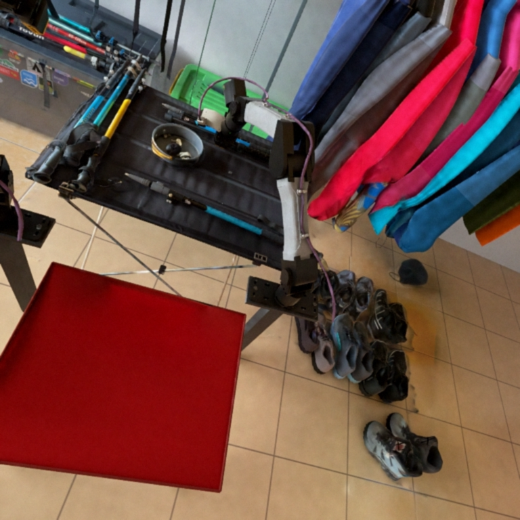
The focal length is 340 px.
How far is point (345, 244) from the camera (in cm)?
191.4
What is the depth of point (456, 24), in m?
1.048
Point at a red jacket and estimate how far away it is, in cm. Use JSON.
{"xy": [432, 111], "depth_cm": 110.1}
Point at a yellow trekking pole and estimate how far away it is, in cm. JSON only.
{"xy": [99, 151], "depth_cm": 94.4}
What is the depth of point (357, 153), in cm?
127.2
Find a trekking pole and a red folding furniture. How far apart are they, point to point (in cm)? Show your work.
Trekking pole: at (45, 178), depth ≈ 84.0 cm
Red folding furniture: at (152, 393), depth ≈ 78.1 cm
Difference in the image plane ≈ 57.3 cm
Depth difference = 84.0 - 78.1 = 5.9 cm
Distance = √(difference in the image plane² + depth difference²) = √(57.3² + 5.9²) = 57.6 cm
